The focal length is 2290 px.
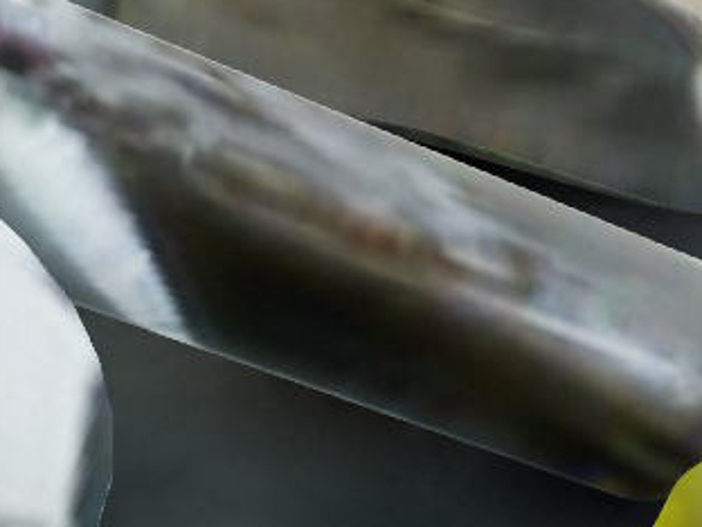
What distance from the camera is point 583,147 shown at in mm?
274

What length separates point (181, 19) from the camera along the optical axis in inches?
10.89

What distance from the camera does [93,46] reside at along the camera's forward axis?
0.21m

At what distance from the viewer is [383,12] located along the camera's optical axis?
0.899 ft

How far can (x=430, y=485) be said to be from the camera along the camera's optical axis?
26.4 cm

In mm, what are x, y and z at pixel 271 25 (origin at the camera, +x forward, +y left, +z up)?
(276, 10, 29)

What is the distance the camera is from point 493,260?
23.1 centimetres

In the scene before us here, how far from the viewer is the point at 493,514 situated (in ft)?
0.86

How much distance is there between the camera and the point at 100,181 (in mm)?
209

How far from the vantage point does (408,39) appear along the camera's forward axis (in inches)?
10.80
